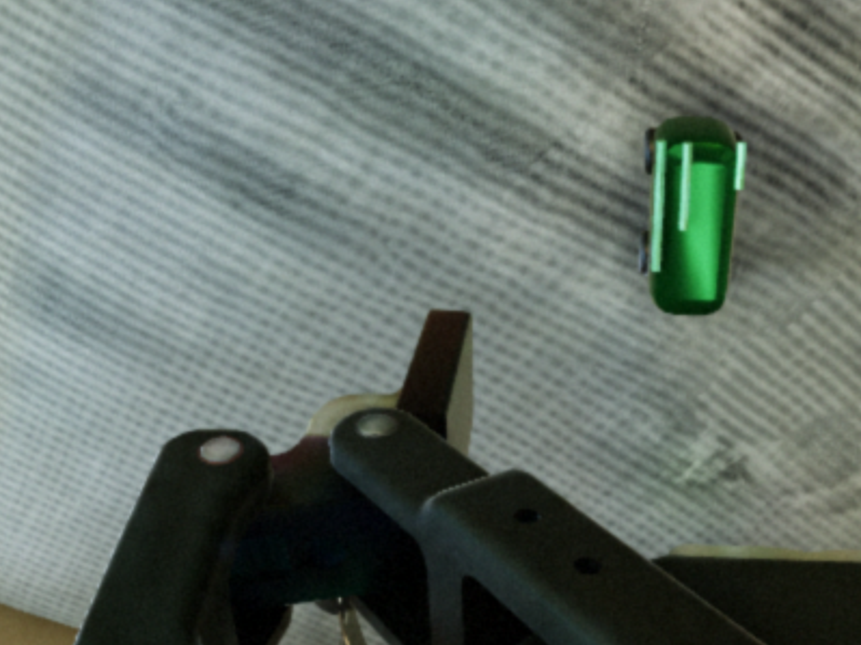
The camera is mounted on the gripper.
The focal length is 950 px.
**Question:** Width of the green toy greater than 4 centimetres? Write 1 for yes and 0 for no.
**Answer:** 0

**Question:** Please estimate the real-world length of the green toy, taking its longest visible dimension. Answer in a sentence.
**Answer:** That's around 5.9 centimetres.

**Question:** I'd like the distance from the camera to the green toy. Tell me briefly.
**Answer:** About 24.7 centimetres.

